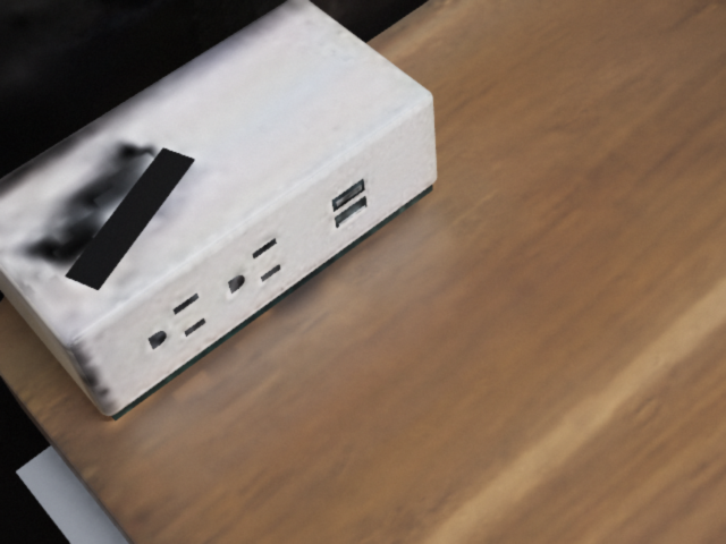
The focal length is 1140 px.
<question>Tell me the distance from the viewpoint to the white power outlet box at (212, 214). (Unit: inches) Leave out the unit.</question>
<answer>13.6</answer>
<question>Nearer to camera: the spot at pixel (298, 532), or the spot at pixel (703, 57)?</question>
<answer>spot at pixel (298, 532)</answer>
<question>how far apart the spot at pixel (703, 57) and the spot at pixel (557, 414)
(Unit: inches) Leave out the unit.</question>
<answer>6.5</answer>
<question>I'm wondering how far the spot at pixel (368, 359) is from the white power outlet box at (212, 214). (Unit: inches) Leave out the unit.</question>
<answer>2.7</answer>
